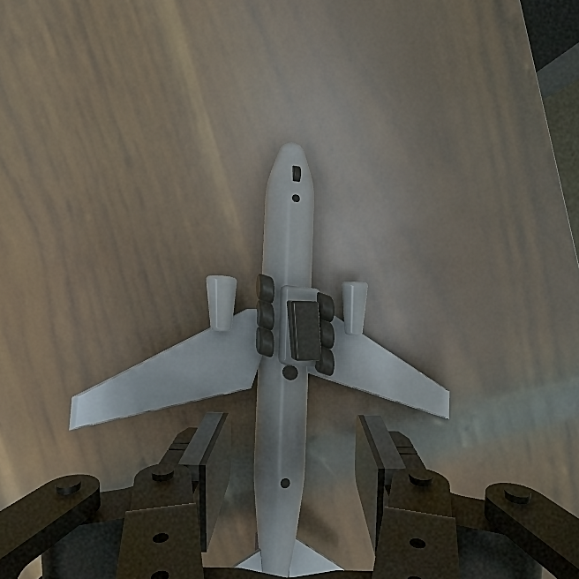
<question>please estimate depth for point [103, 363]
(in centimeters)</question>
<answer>17.7</answer>
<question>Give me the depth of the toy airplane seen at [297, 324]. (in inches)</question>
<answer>5.7</answer>
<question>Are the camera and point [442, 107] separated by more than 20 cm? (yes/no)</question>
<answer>No</answer>
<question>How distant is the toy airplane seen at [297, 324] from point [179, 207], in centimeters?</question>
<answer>6.2</answer>
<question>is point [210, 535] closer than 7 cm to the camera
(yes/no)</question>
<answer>No</answer>
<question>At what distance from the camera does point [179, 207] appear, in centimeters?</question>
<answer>17.0</answer>
